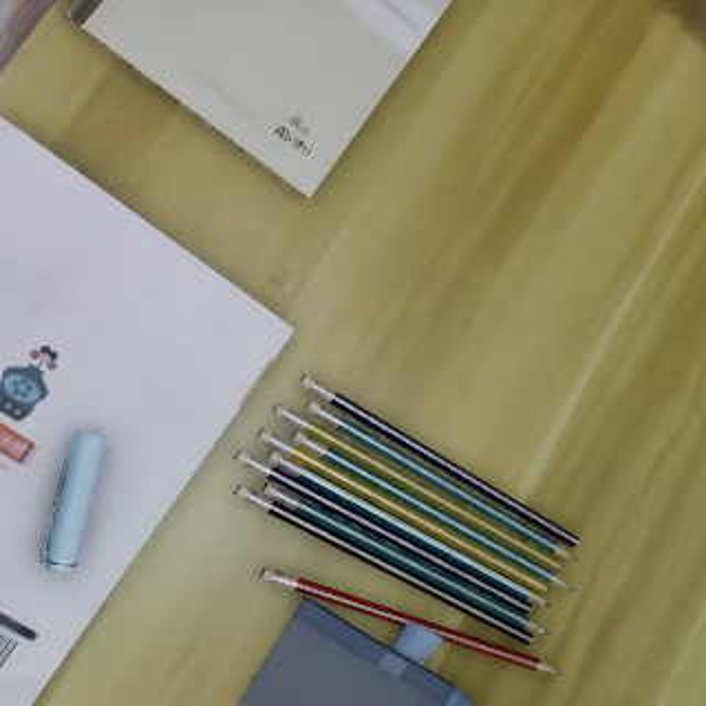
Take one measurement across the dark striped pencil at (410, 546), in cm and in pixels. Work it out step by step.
Physical span ≈ 19.0 cm
Edges: (236, 453), (530, 611)
Apparent span = √((530 − 236)² + (611 − 453)²) = 334 px
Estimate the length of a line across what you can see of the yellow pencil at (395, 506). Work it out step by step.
Physical span ≈ 18.8 cm
Edges: (258, 432), (545, 588)
Apparent span = √((545 − 258)² + (588 − 432)²) = 327 px
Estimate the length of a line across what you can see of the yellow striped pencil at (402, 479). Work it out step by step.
Physical span ≈ 19.0 cm
Edges: (274, 407), (560, 567)
Apparent span = √((560 − 274)² + (567 − 407)²) = 328 px
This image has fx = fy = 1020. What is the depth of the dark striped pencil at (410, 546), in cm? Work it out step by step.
Distance from the camera = focal length × physical span ÷ apparent span = 1020 × 19.0 ÷ 334 = 58.0 cm
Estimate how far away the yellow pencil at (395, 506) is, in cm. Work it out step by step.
Distance from the camera = focal length × physical span ÷ apparent span = 1020 × 18.8 ÷ 327 = 58.6 cm
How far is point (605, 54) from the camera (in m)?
0.622
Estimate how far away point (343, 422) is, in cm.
54.6
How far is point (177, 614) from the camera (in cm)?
51.5
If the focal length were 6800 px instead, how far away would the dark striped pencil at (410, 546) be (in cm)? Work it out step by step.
Distance from the camera = focal length × physical span ÷ apparent span = 6800 × 19.0 ÷ 334 = 386.8 cm
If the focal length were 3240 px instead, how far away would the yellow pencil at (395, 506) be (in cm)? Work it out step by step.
Distance from the camera = focal length × physical span ÷ apparent span = 3240 × 18.8 ÷ 327 = 186.3 cm
